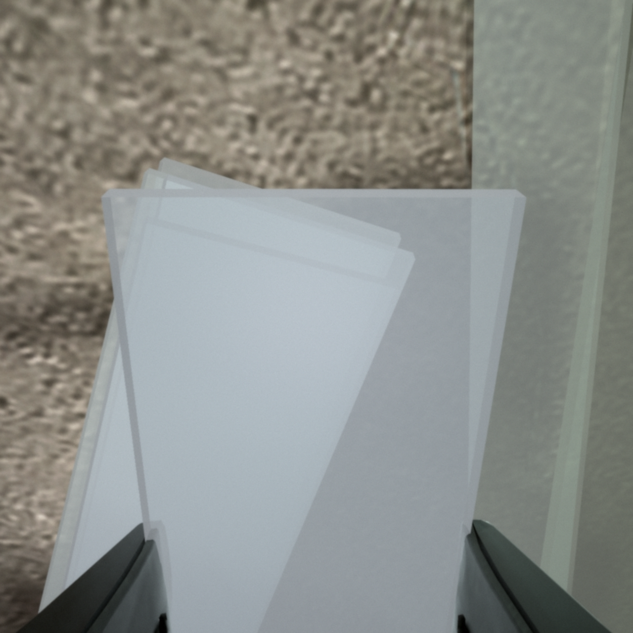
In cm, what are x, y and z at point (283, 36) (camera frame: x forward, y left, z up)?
(10.2, 0.5, 4.5)

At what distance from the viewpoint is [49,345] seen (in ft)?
0.416

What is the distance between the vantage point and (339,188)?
0.368 ft

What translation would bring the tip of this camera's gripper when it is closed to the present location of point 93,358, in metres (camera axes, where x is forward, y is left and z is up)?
(0.037, 0.043, 0.026)

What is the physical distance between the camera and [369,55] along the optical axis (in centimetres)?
10.3

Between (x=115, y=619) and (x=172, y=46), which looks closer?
(x=115, y=619)

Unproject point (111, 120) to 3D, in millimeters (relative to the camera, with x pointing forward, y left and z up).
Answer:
(108, 35, 33)

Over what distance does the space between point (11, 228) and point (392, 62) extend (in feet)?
0.241

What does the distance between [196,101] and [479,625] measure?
88mm

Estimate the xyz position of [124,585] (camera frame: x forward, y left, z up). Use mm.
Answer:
(71, 21, -30)

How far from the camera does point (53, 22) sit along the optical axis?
10.2 cm

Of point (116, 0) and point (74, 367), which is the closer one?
point (116, 0)

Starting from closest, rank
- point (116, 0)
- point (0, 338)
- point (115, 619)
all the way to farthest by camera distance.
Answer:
point (115, 619) < point (116, 0) < point (0, 338)

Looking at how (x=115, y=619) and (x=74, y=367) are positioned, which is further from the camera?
(x=74, y=367)

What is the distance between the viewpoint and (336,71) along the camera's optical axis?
0.341 ft

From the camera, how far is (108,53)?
10.3 cm

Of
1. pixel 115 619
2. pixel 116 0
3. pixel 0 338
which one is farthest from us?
pixel 0 338

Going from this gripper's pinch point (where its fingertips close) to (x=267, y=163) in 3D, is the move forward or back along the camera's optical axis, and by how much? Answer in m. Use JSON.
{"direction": "forward", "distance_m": 0.020}

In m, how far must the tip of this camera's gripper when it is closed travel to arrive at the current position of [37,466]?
0.077

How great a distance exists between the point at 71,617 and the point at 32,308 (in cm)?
7.4

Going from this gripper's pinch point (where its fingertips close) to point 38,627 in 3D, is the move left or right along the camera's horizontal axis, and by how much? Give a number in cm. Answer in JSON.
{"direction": "left", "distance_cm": 2.6}

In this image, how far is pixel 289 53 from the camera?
0.338 ft

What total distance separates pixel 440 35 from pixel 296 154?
3.0 cm

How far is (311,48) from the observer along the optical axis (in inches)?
4.04

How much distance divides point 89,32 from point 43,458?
0.087 metres

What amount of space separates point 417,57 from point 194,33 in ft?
0.118

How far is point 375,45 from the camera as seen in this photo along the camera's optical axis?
0.335 ft
